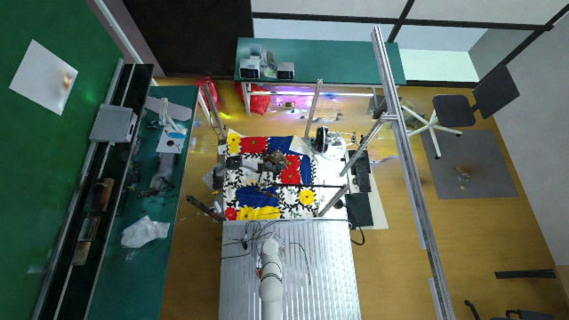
What's the range from the camera to the rotary phone at [276, 158]?
Its depth is about 225 centimetres.

what is distance of the grey rectangular block at [118, 122] to the camera
Roughly 204 centimetres.

Please report the distance between the lens and the crumpled white sheet at [150, 228].
The depth is 212 centimetres.

Could you estimate how far the laptop at [362, 204] is from the camera?
Its depth is about 224 centimetres.

